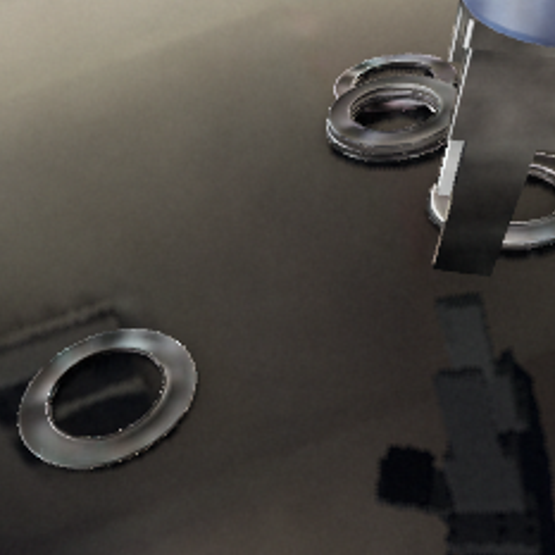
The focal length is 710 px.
Question: Could you check which is nearer to the camera, the spot at pixel (113, 487) or the grey ring near (179, 360)?
Answer: The spot at pixel (113, 487).

Question: Estimate the distance that separates the grey ring near (179, 360) and the spot at pixel (67, 344).
Answer: Around 0.052 m.

Question: The spot at pixel (67, 344) is how far from the camera?
Answer: Around 0.282 m.

Question: As seen in the photo, which lies farther from the camera: the spot at pixel (549, 177) or the spot at pixel (198, 475)?
Answer: The spot at pixel (549, 177).

Question: checking depth order, the spot at pixel (434, 372) or the spot at pixel (360, 134) nearer the camera?
Answer: The spot at pixel (434, 372).

Question: Estimate how far from the lens the spot at pixel (67, 441) is.
Answer: Around 0.239 m.

